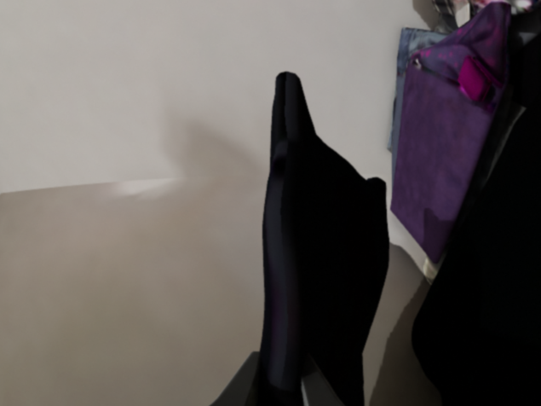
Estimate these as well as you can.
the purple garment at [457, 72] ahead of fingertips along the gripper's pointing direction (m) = 0.26
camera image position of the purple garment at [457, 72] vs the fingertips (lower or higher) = higher
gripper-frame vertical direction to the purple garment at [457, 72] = up
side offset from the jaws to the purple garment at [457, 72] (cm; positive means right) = +18
